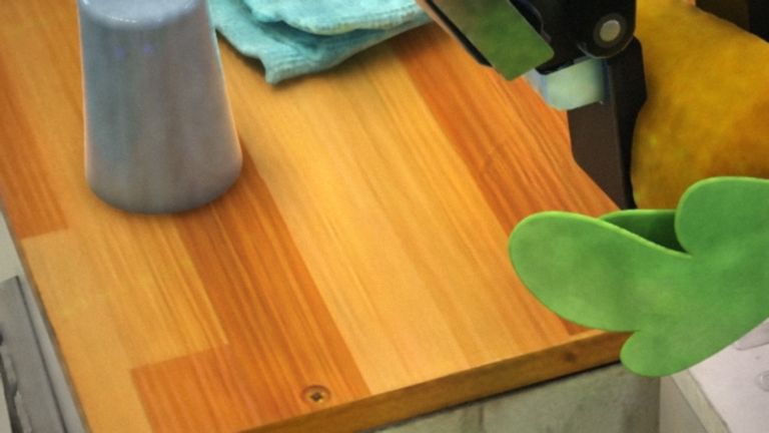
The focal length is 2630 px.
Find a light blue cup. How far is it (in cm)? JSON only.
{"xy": [156, 147], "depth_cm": 78.1}
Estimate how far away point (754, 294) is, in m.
0.455
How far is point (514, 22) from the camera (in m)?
0.453
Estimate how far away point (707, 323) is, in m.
0.454
